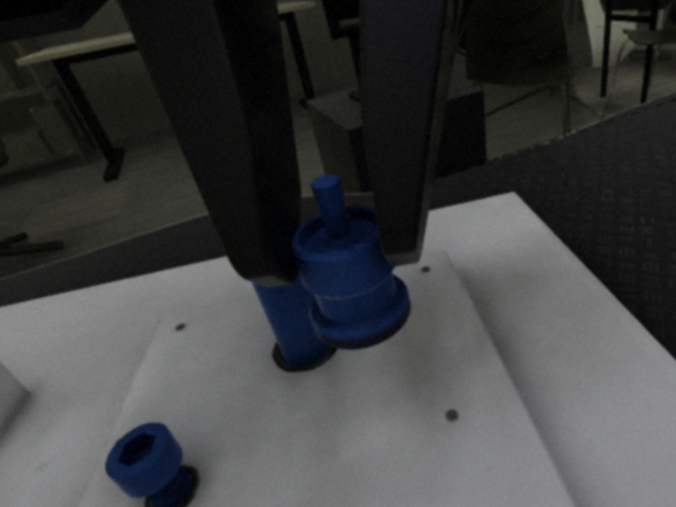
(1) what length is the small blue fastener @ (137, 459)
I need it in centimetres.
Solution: 2.1
